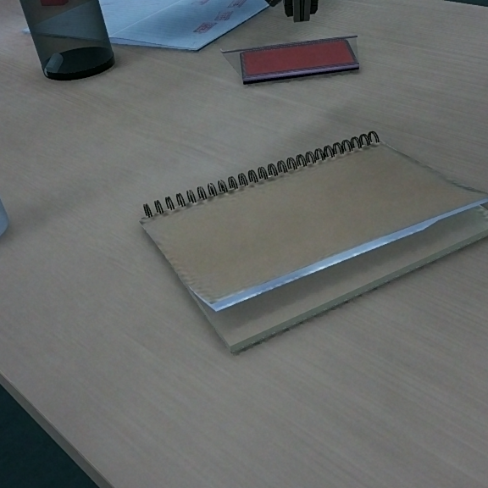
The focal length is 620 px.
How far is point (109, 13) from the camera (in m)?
0.887
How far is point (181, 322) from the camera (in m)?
0.369
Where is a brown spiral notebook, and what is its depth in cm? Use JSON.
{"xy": [274, 280], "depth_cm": 36.3}
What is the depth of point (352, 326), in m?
0.355
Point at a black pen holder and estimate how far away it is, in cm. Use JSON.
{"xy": [67, 47], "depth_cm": 67.7}
